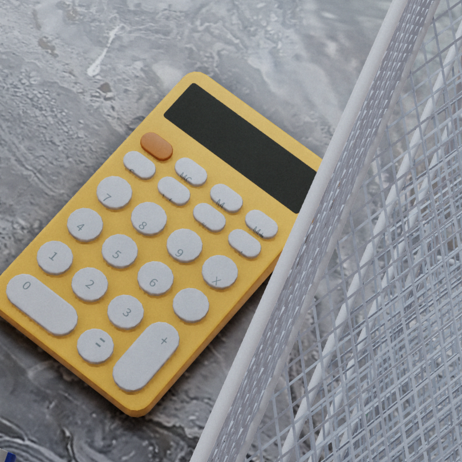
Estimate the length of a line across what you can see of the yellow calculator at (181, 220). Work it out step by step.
Real size ≈ 13.9 cm
Edges: (58, 361), (269, 121)
Size in the image = sqrt((269 - 58)^2 + (361 - 121)^2) = 320 px
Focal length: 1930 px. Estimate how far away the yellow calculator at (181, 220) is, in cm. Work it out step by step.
Distance = focal length * real size / size in the image = 1930 * 13.9 / 320 = 83.8 cm
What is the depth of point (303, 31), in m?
0.878
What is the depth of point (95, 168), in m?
0.841
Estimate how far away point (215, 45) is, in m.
0.871
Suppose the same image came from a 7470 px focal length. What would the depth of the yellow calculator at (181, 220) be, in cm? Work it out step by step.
Distance = focal length * real size / size in the image = 7470 * 13.9 / 320 = 324.5 cm
